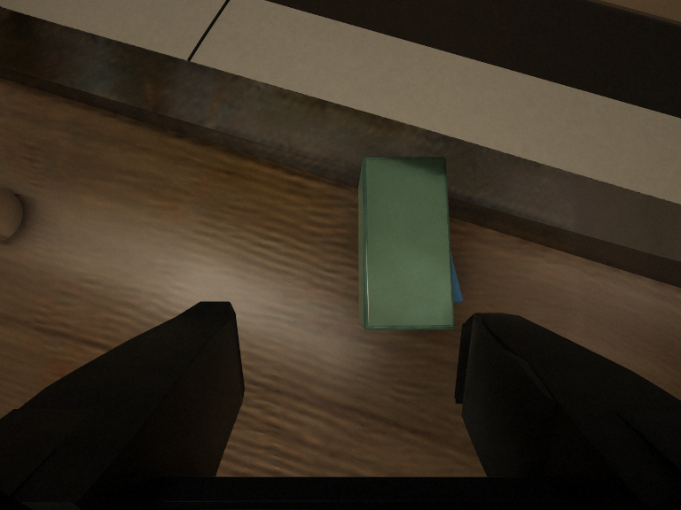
In terms of distance to the camera, between the green rectangular block at pixel <397, 235> and the spot at <379, 399> the larger belongs to the spot at <379, 399>.
The scene depth at the spot at <230, 126> is 18.6 cm.
Measured from the camera, the spot at <353, 260> is 17.4 cm away.
From the lens, the spot at <424, 437> is about 16.0 cm away.
The spot at <479, 475> is at a depth of 15.8 cm.
Along the camera's viewing axis, the spot at <43, 127> is 18.6 cm out.
The distance from the green rectangular block at pixel <397, 235> to the spot at <230, 126> is 12.5 cm.
